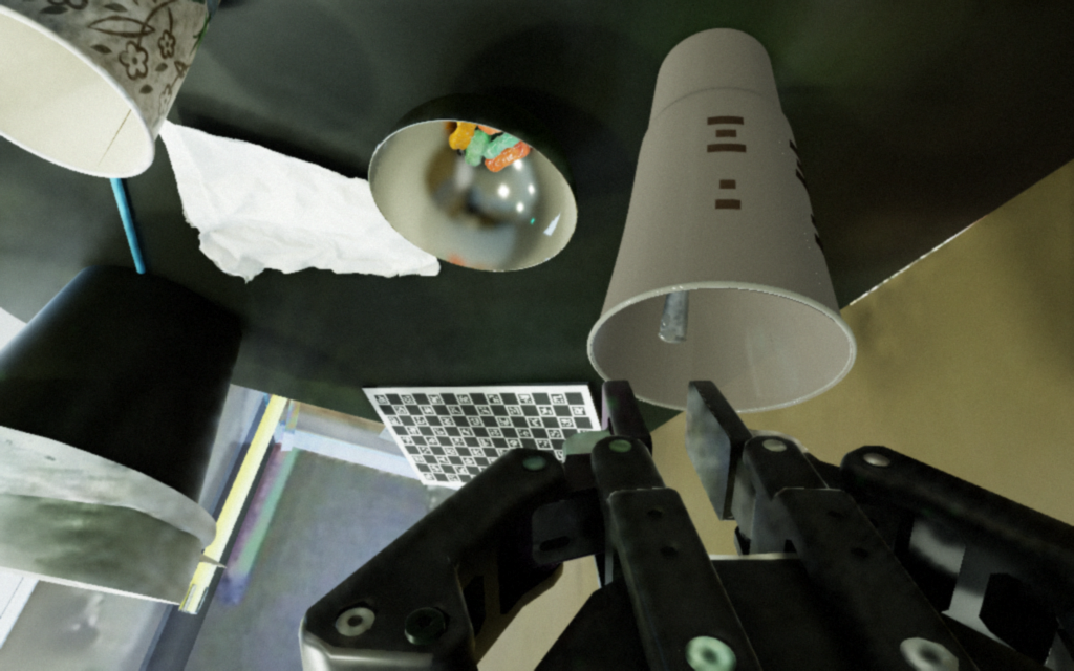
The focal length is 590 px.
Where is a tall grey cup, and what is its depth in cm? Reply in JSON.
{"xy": [721, 204], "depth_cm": 21.4}
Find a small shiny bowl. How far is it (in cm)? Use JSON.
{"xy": [435, 187], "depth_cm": 39.0}
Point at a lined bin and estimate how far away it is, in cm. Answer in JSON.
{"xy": [130, 526], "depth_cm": 48.2}
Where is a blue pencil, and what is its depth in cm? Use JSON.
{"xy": [115, 182], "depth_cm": 46.5}
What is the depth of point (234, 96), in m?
0.380
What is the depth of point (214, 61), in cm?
35.9
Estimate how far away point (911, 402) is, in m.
0.382
